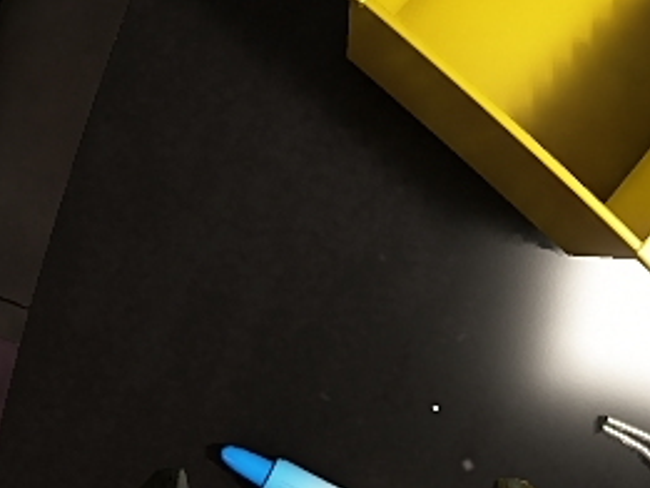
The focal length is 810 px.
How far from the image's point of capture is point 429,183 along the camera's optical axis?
28.6cm

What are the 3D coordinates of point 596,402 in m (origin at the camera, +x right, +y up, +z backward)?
(0.100, -0.059, -0.285)

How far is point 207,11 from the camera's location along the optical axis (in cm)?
28.7

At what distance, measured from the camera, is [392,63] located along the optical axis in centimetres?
24.1

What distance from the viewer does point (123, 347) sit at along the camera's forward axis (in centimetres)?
28.7

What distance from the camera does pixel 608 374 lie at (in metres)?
0.285

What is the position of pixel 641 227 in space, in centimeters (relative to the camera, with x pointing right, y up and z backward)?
(9.2, 0.5, -22.3)

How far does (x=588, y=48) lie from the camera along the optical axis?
0.281 metres

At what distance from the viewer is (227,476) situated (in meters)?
0.287

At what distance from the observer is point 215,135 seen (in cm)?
28.7

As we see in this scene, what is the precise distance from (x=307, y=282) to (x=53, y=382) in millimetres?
102

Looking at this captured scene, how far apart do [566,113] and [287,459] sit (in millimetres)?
161

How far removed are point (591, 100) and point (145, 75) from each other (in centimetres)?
16.3

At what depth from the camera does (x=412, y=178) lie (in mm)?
286

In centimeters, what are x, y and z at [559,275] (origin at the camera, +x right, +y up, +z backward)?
(8.5, -1.1, -28.5)
